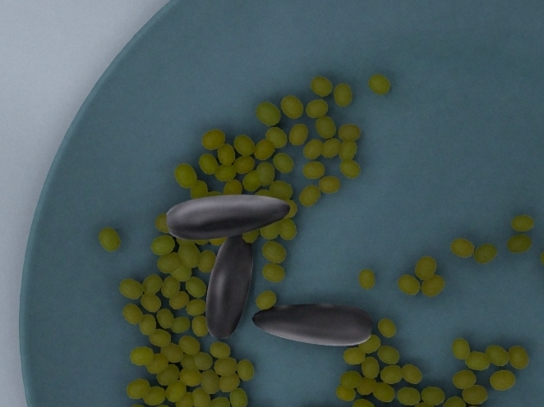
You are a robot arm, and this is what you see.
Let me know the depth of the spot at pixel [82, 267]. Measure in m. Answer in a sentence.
From where the picture was taken, the spot at pixel [82, 267] is about 0.14 meters away.

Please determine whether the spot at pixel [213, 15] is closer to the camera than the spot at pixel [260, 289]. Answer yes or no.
Yes

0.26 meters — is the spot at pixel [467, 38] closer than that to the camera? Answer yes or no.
Yes

